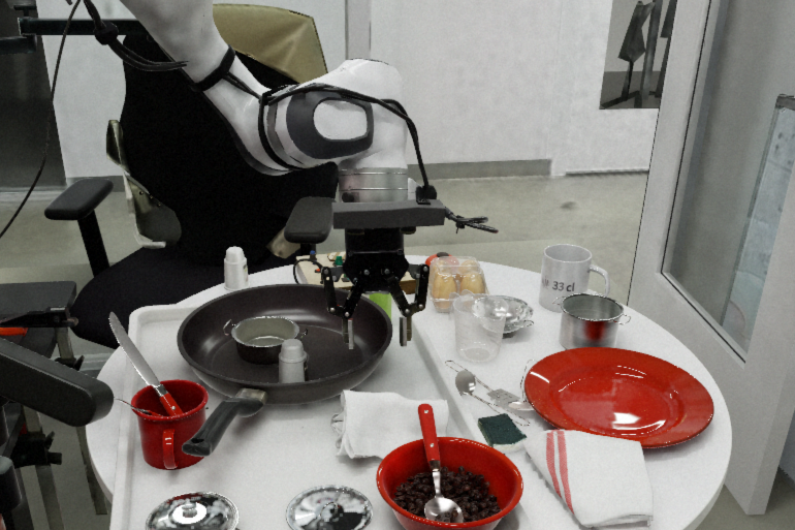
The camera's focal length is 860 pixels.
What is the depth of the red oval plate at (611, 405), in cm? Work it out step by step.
True size ~ 25.8 cm
Edge pixels: (526, 374), (713, 416)
Apparent size = sqrt((713 - 526)**2 + (416 - 374)**2) = 192 px
Depth = focal length * true size / apparent size = 860 * 25.8 / 192 = 115.6 cm
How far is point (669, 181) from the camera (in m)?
2.492
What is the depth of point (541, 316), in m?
1.458
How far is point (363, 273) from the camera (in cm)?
107.3
